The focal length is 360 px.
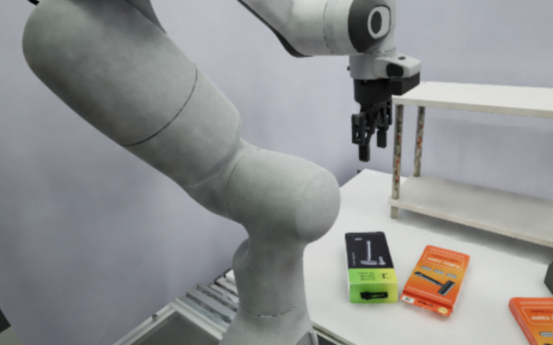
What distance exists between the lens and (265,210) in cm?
42.7

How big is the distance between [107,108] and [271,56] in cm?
64.7

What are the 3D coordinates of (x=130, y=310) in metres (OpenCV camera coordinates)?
(-0.290, 0.279, 0.730)

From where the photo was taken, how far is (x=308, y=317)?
0.59 metres

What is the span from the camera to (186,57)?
34.7 centimetres

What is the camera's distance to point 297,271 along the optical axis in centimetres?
52.8

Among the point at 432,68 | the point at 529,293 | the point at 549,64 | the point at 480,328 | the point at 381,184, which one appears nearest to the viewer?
the point at 480,328

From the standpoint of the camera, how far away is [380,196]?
3.689 ft

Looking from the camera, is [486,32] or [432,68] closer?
[486,32]

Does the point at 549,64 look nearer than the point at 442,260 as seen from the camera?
No

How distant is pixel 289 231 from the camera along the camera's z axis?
0.42 meters

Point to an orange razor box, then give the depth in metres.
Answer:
[444, 265], 0.758 metres

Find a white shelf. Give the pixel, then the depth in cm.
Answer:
(423,189), 100.1 cm

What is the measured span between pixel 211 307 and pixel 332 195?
48.6 cm

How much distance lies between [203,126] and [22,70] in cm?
34.9

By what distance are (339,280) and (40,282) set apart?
56.2 centimetres

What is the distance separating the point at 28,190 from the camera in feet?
1.85

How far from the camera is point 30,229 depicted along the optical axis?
1.884 ft

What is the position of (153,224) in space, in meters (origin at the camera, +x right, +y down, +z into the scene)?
(-0.244, 0.105, 0.734)
